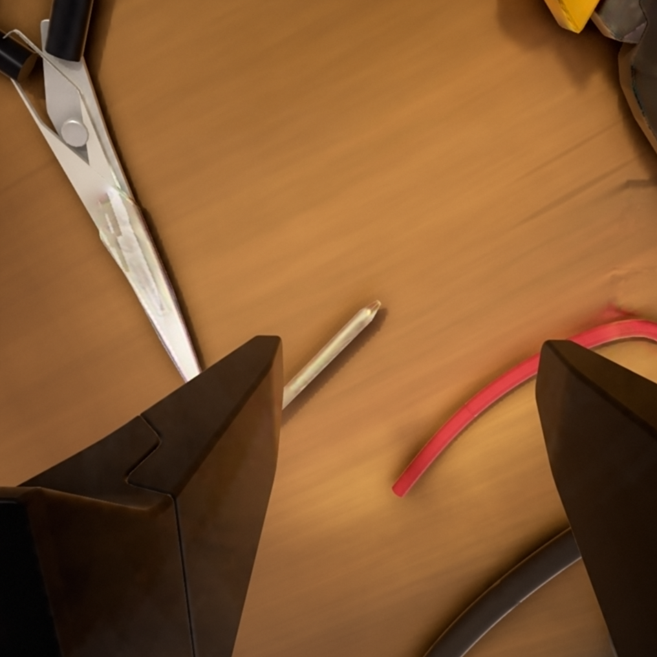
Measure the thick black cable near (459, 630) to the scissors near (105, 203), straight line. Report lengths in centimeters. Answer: 16.9 centimeters
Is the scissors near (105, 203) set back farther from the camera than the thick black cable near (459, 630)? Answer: no
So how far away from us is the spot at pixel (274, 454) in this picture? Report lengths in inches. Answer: 4.1 inches
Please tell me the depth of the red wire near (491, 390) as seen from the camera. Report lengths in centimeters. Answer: 19.3 centimeters
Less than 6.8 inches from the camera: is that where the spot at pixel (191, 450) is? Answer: yes
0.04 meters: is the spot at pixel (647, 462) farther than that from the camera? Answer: yes
